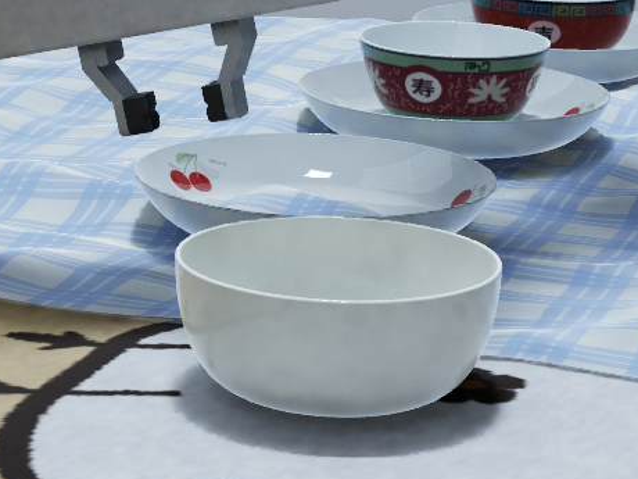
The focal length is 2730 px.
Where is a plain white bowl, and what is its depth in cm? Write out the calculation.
Position in the image: (309, 347)
Opposite edges: (182, 317), (495, 317)
Apparent size = 495 − 182 = 313 px
Actual size ≈ 12.9 cm
Distance from the camera = focal length × actual size ÷ apparent size = 2730 × 12.9 ÷ 313 = 112.5 cm
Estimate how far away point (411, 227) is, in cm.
121.0
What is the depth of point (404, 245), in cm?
121.2
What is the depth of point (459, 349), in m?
1.115
